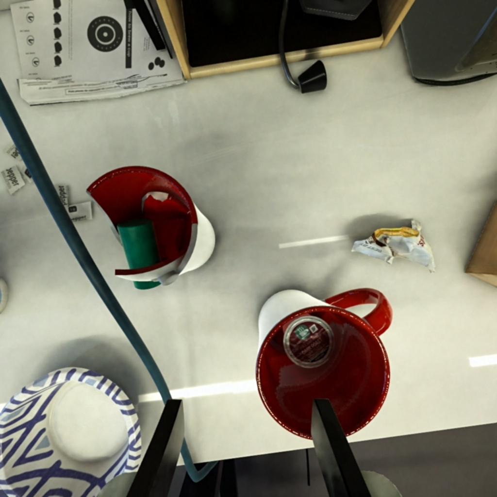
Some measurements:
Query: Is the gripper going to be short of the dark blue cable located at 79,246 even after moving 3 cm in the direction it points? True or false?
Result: True.
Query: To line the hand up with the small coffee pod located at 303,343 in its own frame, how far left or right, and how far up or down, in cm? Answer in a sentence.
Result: To center the small coffee pod located at 303,343 on the tool axis, the gripper moves 5.2 cm right and 2.7 cm down.
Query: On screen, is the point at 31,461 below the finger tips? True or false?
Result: True.
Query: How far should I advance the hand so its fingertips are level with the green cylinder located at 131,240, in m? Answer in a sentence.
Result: The fingertips would draw even with the green cylinder located at 131,240 after a forward move of 0.080 m.
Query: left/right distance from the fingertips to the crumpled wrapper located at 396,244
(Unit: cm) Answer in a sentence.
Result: For the fingers to line up with the crumpled wrapper located at 396,244, the hand should shift 16.2 cm right.
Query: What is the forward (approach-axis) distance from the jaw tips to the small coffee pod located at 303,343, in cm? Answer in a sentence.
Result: Projected onto the approach axis, the distance from the fingertips to the small coffee pod located at 303,343 comes to 8.8 cm.
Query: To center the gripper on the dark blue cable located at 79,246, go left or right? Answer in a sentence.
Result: To line up with the dark blue cable located at 79,246, the gripper must shift left.
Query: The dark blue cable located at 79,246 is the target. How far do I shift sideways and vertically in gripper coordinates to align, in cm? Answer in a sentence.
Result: The alignment correction needed for the dark blue cable located at 79,246 in gripper coordinates is 11.6 cm left and 7.5 cm up.
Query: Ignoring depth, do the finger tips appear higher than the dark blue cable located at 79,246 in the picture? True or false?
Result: False.
